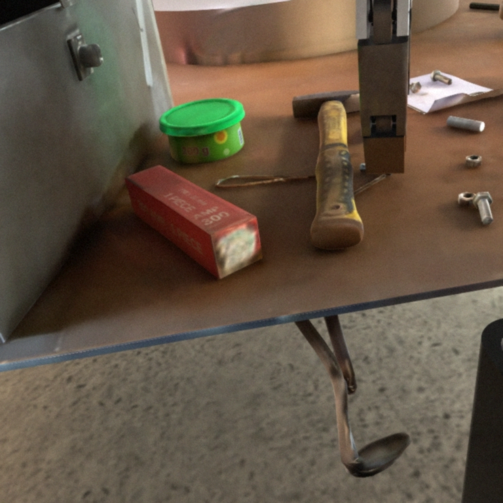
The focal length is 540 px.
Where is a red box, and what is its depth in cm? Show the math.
Location: (158, 196)
Opposite edges: (173, 243), (212, 193)
Size in the image = √((212 - 173)² + (243 - 193)²) = 63 px
Real size ≈ 5.3 cm
Distance from the camera = focal length · real size / size in the image = 540 · 5.3 / 63 = 45.4 cm
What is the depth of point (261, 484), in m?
1.052
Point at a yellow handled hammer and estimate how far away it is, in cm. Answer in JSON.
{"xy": [331, 214], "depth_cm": 41.2}
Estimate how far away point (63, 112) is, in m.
0.460
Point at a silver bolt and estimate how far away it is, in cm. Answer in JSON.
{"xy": [483, 200], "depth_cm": 42.7}
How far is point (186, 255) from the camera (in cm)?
43.9
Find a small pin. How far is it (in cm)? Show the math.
Location: (470, 122)
Opposite edges: (446, 120), (483, 127)
Size in the image = √((483 - 446)² + (127 - 120)²) = 38 px
Real size ≈ 3.9 cm
Distance from the camera = focal length · real size / size in the image = 540 · 3.9 / 38 = 55.4 cm
